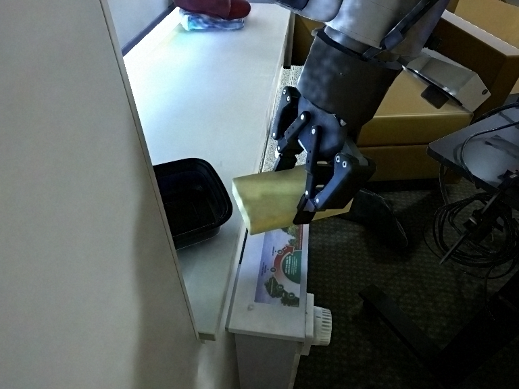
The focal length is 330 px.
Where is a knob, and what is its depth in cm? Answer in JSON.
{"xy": [319, 321], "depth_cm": 55.5}
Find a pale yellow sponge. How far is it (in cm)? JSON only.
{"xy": [272, 197], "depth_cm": 34.5}
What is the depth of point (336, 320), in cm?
118.3
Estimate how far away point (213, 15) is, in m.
1.02
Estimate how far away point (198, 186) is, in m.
0.52
